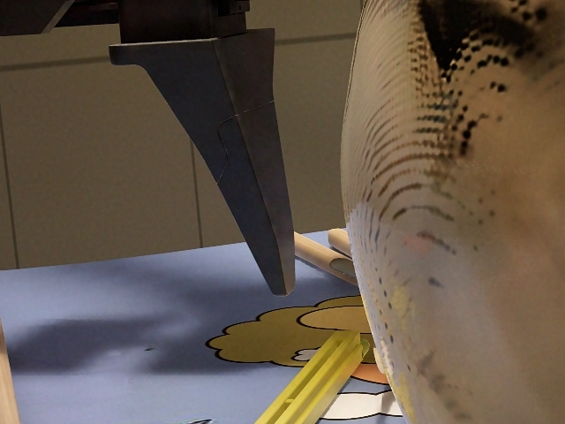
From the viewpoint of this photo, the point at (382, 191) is 7.8 inches away.
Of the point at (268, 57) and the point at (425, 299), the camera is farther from the point at (268, 57).
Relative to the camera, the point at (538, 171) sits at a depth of 7.0 inches.
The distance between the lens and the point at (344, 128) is 8.4 inches.
